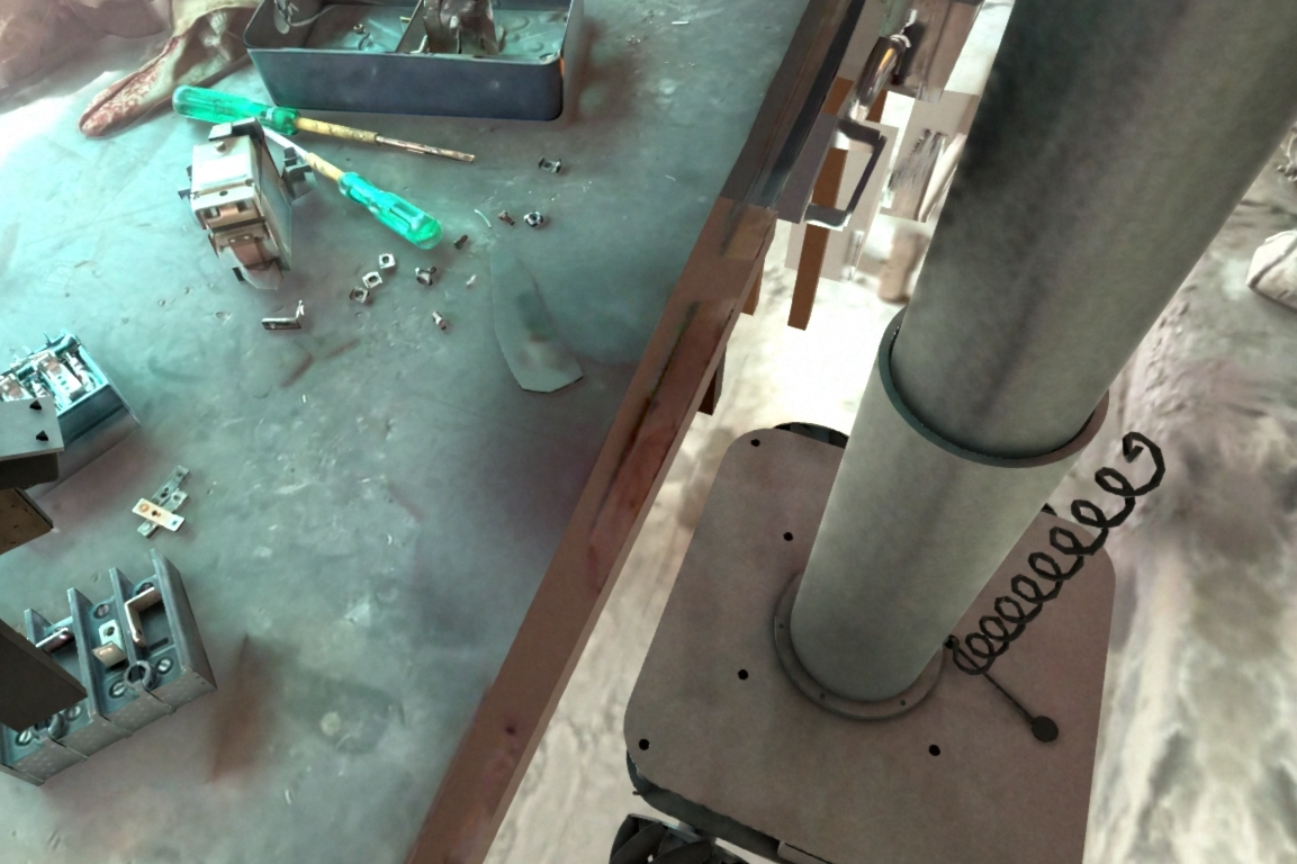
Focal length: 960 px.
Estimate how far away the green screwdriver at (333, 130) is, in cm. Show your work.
Real size ≈ 22.7 cm
Endpoints: (172, 98), (474, 158)
Size in pixels = sqrt((474 - 172)^2 + (158 - 98)^2) = 308 px
Depth = focal length * real size / size in pixels = 960 * 22.7 / 308 = 70.8 cm
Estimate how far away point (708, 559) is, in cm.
120.2
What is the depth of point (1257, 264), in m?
1.53
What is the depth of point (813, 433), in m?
1.44
